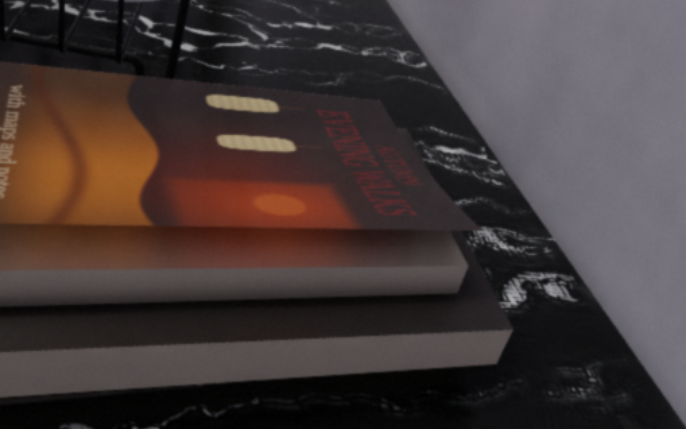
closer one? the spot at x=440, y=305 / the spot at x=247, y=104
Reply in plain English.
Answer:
The spot at x=440, y=305, it seems.
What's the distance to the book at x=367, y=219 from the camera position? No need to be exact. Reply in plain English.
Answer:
Maybe 27 cm.
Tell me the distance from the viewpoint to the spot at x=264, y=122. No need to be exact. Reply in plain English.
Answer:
Roughly 34 cm from the viewpoint.
